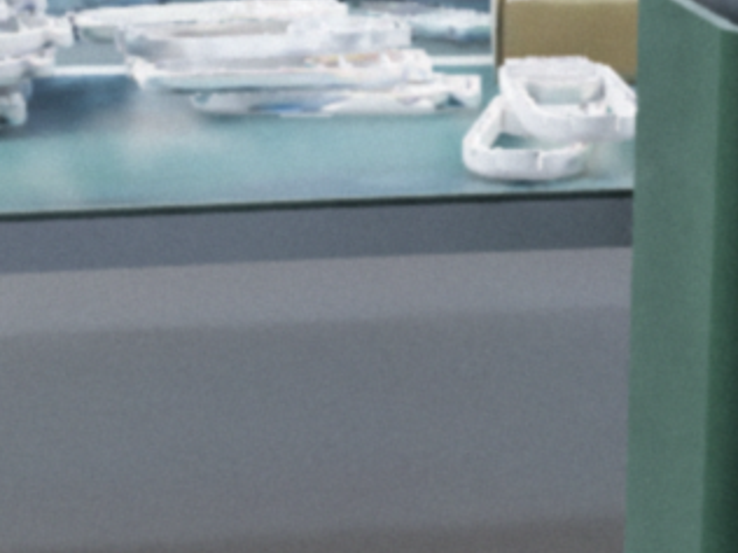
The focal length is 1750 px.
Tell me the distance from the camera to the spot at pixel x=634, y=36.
1.075 metres
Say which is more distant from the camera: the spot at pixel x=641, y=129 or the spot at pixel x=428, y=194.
the spot at pixel x=428, y=194
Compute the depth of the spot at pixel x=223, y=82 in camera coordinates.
0.992 metres
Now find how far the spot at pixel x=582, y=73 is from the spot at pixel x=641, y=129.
0.291 metres
